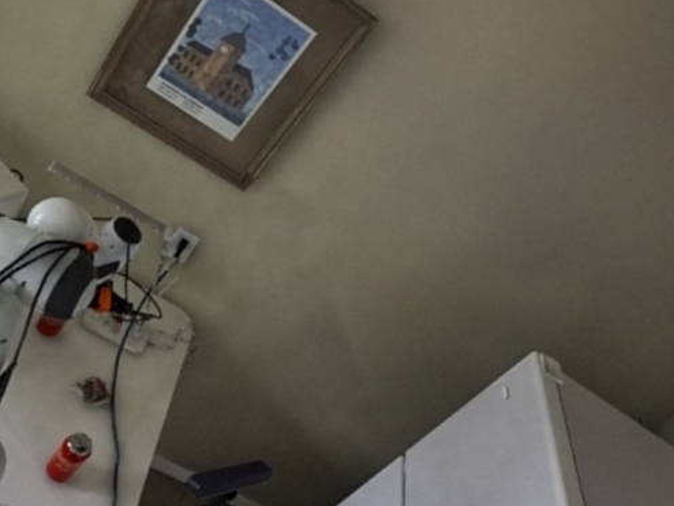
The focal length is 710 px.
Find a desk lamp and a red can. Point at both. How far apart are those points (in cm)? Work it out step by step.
Desk lamp: pixel (152, 221), depth ≈ 175.7 cm
Red can: pixel (57, 469), depth ≈ 155.0 cm
Offset in the image plane ≈ 57.8 cm
Depth offset = 175.7 − 155.0 = 20.7 cm
Distance = √(offset in the image plane² + depth offset²) = √(57.8² + 20.7²) = 61.4 cm
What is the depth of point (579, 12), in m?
1.626
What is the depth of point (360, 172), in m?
1.892
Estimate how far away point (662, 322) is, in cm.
214.8
